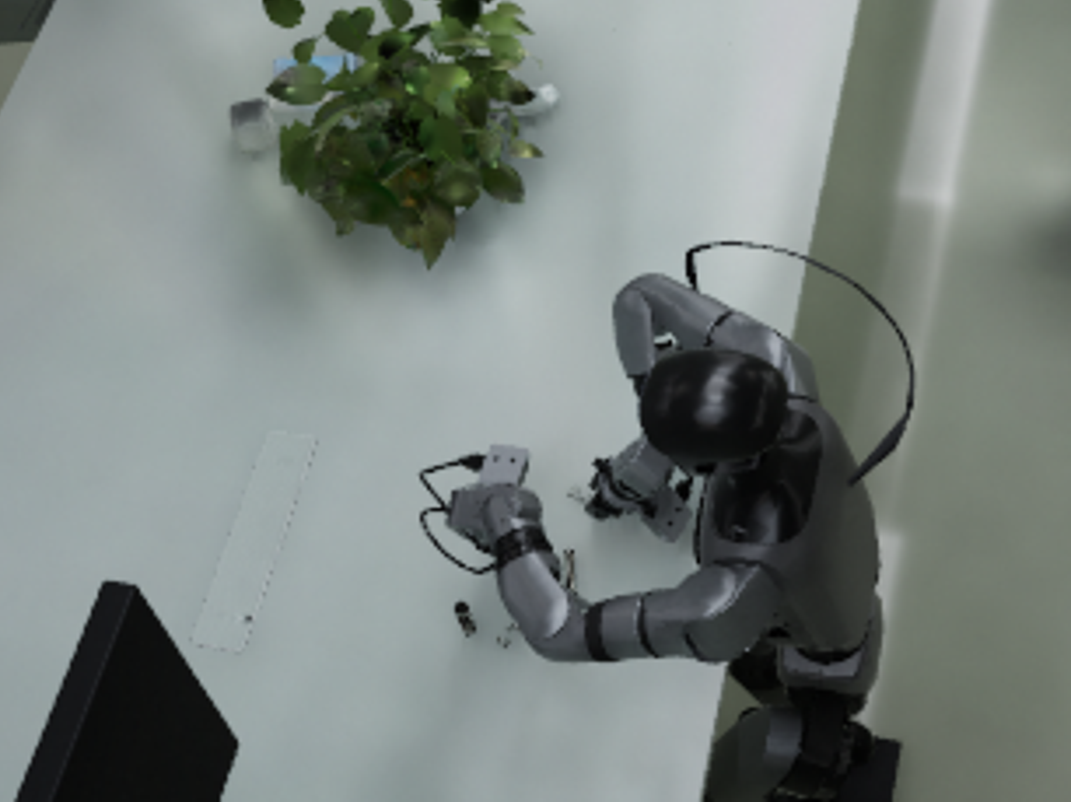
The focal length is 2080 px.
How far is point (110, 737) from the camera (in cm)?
158.5
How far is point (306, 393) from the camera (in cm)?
264.7
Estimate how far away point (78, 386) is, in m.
2.682
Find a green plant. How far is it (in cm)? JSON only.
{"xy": [407, 190], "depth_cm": 266.2}
